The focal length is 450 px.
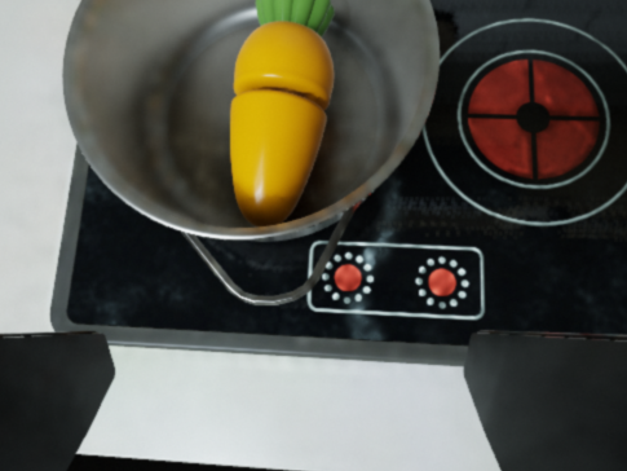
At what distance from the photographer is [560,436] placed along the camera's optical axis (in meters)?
0.06

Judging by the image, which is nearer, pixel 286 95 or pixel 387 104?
pixel 286 95

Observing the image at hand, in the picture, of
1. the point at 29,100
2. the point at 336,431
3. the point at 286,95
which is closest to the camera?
the point at 286,95

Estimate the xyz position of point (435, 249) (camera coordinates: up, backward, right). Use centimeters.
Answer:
(-0.5, -18.2, 4.9)

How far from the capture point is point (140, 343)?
18.3cm

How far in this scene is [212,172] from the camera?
0.629 ft

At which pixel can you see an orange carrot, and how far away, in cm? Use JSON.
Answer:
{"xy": [272, 86], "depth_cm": 16.0}

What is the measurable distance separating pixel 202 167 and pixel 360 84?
0.251 ft

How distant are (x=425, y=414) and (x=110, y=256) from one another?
0.14m

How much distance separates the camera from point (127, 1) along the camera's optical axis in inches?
6.45

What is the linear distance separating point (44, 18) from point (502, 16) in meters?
0.21

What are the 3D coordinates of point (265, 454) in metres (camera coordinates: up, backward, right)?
(-0.084, -0.177, -0.018)

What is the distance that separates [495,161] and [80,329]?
0.18 m

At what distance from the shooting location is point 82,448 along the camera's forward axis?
7.16 inches

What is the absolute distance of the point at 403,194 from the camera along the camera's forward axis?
18.6 centimetres

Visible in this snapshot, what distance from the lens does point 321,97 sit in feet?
0.54

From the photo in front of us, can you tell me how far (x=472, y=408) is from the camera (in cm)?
17.6

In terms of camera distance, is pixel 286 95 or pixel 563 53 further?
pixel 563 53
